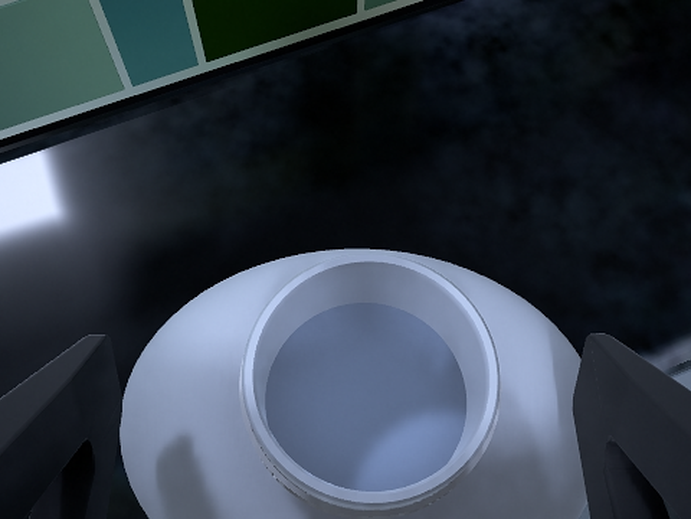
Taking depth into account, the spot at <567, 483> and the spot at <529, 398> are 0.6 in apart.
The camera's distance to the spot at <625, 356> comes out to 4.2 in.
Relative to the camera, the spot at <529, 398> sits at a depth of 5.2 in.
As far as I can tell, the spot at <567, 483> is 5.2 in from the camera.
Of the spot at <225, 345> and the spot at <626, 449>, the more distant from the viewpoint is the spot at <225, 345>.
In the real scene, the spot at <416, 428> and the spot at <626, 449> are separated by 1.7 in, point to point.
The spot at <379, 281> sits 5.0 in from the camera.
